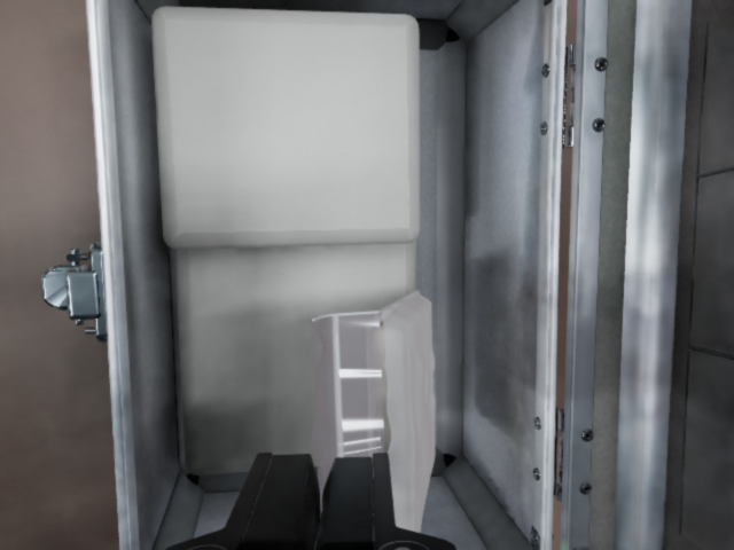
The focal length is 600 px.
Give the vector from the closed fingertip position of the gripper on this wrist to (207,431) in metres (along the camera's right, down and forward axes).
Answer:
(-0.059, 0.009, 0.101)

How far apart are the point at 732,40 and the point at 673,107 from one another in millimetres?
27

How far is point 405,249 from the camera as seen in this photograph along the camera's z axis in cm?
27.3

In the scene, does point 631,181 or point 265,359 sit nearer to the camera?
point 631,181

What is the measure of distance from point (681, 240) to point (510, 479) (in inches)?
4.98

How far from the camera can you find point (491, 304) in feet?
0.933

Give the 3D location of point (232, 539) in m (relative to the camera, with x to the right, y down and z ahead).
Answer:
(-0.028, 0.054, 0.124)

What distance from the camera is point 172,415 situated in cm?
30.0

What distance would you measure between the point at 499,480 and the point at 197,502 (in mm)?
149

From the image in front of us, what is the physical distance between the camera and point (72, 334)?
0.315 meters

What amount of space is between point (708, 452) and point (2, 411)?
0.323 m

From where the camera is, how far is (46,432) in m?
0.318

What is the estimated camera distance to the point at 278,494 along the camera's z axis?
0.471 ft

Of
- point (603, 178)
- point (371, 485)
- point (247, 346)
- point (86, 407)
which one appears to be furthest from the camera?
point (86, 407)

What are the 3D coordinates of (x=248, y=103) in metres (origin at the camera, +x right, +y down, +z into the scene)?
(-0.047, -0.068, 0.240)

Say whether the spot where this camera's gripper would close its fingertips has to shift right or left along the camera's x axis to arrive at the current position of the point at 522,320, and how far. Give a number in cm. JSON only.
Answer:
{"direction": "right", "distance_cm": 7.6}

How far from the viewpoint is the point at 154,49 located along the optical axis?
0.777 feet

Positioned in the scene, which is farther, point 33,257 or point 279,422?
point 33,257

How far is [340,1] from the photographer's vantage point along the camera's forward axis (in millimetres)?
279

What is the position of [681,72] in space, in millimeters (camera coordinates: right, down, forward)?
(106, -68, 203)

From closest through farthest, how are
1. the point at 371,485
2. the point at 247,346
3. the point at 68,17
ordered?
the point at 371,485 < the point at 247,346 < the point at 68,17

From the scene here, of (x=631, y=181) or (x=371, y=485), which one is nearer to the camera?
(x=371, y=485)

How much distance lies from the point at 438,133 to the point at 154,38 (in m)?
0.151

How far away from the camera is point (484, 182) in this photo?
0.948 feet

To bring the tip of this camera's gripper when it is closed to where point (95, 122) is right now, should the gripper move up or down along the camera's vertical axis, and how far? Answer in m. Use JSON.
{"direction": "up", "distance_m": 0.109}

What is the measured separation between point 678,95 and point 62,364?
1.005 ft

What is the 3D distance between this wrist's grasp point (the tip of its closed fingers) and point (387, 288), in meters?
0.121
